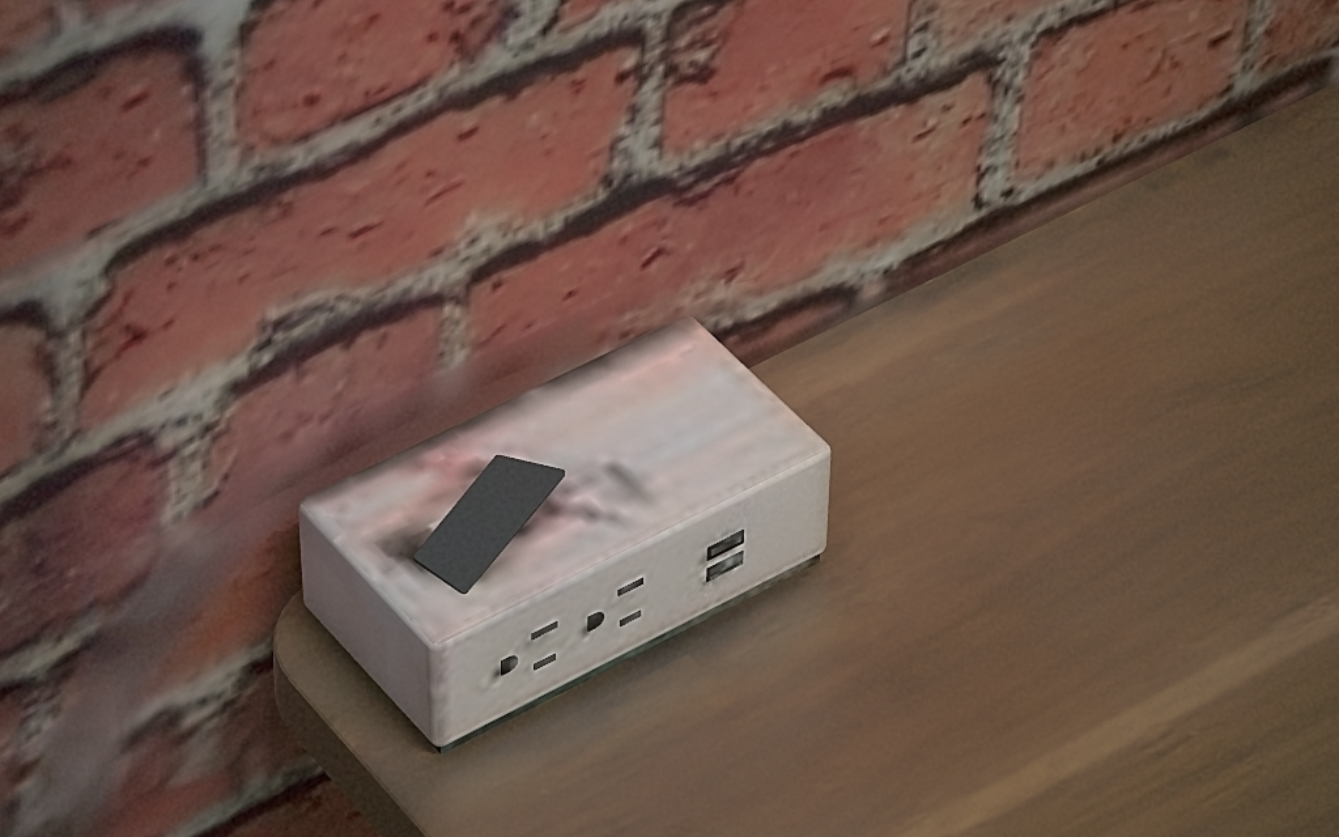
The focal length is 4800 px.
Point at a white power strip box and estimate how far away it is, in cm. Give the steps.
Pixel: (480, 623)
Edges: (340, 642), (794, 414)
Apparent size = √((794 − 340)² + (642 − 414)²) = 508 px
True size ≈ 14.7 cm
Depth = focal length × true size ÷ apparent size = 4800 × 14.7 ÷ 508 = 138.9 cm
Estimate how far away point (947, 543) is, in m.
1.423
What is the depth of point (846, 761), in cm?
136.0
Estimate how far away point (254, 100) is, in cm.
127.5
